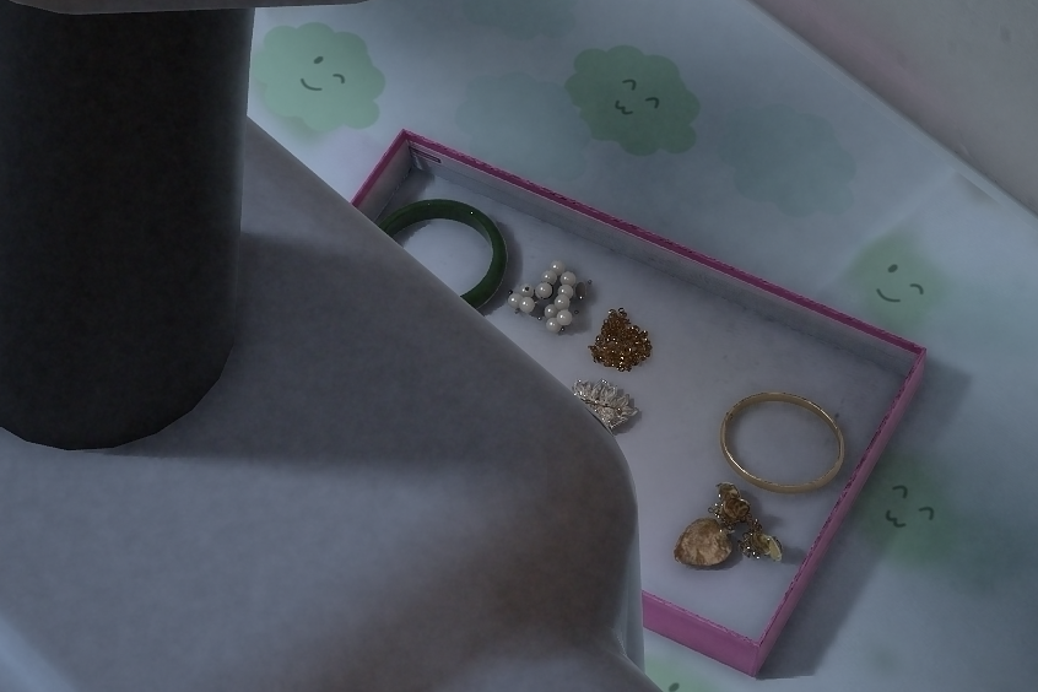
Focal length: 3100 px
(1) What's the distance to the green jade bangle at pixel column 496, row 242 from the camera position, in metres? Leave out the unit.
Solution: 1.6
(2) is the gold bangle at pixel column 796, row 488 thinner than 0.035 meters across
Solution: no
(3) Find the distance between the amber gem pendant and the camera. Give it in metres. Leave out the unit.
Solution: 1.5
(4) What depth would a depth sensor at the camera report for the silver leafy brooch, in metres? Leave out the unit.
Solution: 1.6
